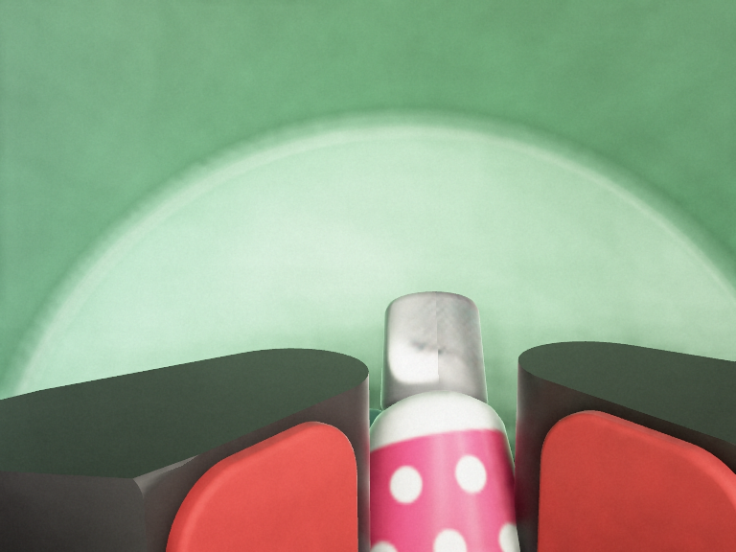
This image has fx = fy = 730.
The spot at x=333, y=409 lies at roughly 9.5 cm from the camera.
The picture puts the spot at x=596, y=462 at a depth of 9.2 cm.
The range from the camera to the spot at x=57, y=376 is 19.9 cm.
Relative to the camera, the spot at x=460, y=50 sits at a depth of 17.3 cm.
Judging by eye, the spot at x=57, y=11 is 12.6 cm from the camera.
